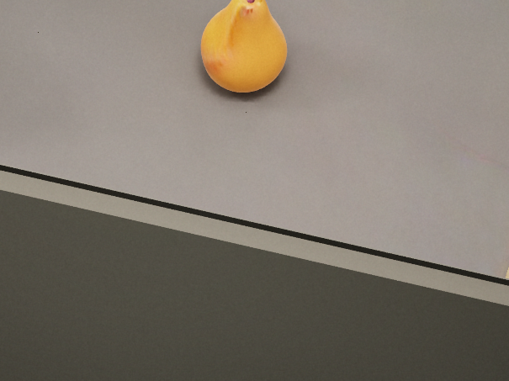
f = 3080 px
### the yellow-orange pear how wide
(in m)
0.07

